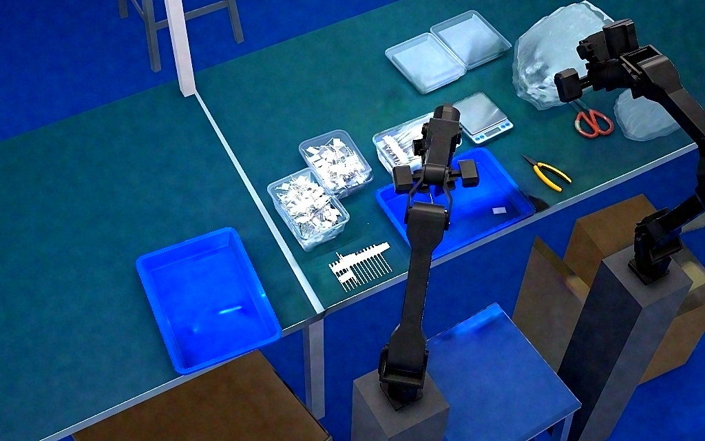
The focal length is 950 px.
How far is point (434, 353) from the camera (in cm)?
223.1
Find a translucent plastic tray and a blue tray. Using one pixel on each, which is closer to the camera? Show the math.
Translucent plastic tray: at (427, 64), depth ≈ 241.2 cm
Blue tray: at (235, 315), depth ≈ 197.9 cm
Depths: 197.9 < 241.2
Answer: blue tray
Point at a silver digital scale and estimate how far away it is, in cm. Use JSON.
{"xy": [489, 125], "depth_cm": 229.0}
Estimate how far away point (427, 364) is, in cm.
221.4
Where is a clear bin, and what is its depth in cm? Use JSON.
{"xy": [375, 139], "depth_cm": 220.5}
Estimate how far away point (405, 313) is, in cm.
177.7
